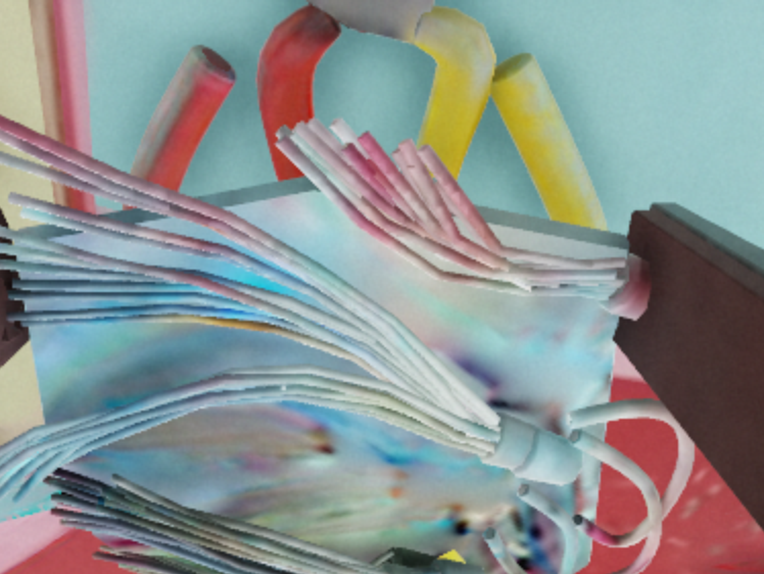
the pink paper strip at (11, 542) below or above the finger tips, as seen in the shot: below
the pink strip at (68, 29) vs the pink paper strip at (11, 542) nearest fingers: pink strip
